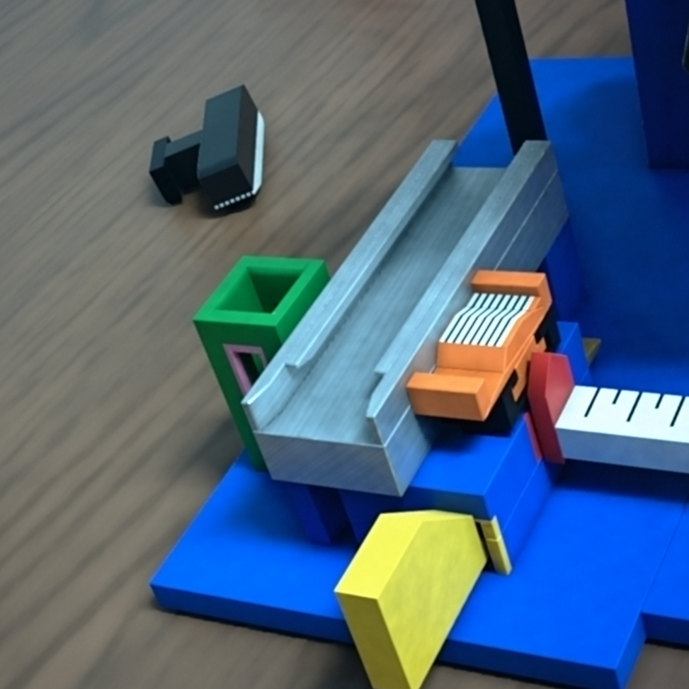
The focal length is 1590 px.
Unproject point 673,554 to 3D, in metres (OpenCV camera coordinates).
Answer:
(0.072, 0.046, 0.345)

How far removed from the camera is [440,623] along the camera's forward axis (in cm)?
33.6

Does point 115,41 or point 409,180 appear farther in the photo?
point 115,41

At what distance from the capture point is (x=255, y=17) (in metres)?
0.67

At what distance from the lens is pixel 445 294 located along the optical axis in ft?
1.19

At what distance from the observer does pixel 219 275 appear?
0.51m

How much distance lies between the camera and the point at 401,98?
572 mm

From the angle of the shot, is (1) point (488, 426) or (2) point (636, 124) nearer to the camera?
(1) point (488, 426)

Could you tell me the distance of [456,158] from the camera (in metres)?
0.51

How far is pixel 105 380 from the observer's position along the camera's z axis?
18.91 inches

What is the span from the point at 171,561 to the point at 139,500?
0.04 metres

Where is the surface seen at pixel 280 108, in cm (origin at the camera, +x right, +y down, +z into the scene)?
(-2.4, -8.8, 59.2)

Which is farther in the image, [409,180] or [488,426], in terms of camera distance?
[409,180]

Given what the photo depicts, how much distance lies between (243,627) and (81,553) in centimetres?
6.1

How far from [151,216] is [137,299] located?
52 millimetres

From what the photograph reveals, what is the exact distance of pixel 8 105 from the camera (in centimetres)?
66.5

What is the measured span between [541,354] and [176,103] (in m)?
0.31
